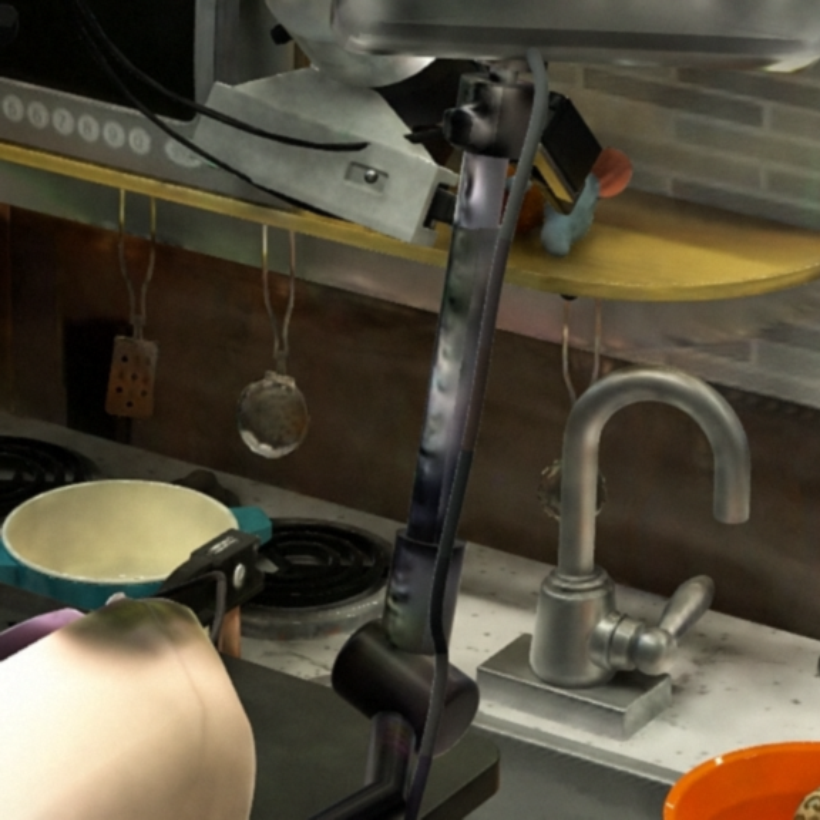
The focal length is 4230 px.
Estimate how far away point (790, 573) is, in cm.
229.7
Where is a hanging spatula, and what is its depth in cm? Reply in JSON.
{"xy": [114, 399], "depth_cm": 240.3}
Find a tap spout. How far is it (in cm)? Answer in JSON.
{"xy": [615, 389], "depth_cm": 214.0}
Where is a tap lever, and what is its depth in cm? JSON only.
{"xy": [645, 656], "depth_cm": 217.7}
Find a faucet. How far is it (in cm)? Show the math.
Location: (540, 682)
Edge pixels: (533, 627), (654, 718)
Size in pixels = √((654 - 533)² + (718 - 627)²) = 151 px
True size ≈ 7.9 cm
Distance = focal length · true size / size in pixels = 4230 · 7.9 / 151 = 221.3 cm
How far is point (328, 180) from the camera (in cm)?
196.0
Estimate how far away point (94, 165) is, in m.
2.23
